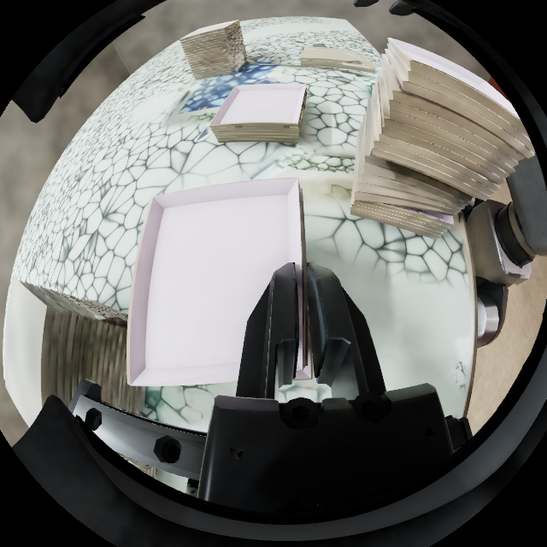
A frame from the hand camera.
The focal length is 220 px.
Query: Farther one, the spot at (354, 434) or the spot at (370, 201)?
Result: the spot at (370, 201)
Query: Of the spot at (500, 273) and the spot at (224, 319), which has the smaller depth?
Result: the spot at (224, 319)
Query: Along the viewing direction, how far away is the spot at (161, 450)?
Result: 2.8 centimetres
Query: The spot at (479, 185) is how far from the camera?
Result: 9.0 centimetres
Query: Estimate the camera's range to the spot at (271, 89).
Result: 22.5 centimetres
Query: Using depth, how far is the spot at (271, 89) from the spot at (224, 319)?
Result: 30.4 centimetres
